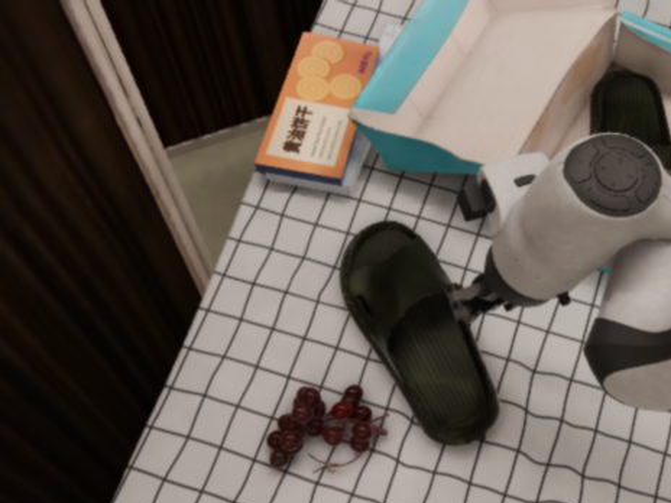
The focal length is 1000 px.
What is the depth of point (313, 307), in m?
1.137
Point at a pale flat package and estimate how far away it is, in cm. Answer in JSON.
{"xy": [359, 146], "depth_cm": 121.4}
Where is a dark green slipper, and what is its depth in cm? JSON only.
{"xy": [438, 366], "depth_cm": 109.4}
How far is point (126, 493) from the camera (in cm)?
103.7
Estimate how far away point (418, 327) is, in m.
1.118
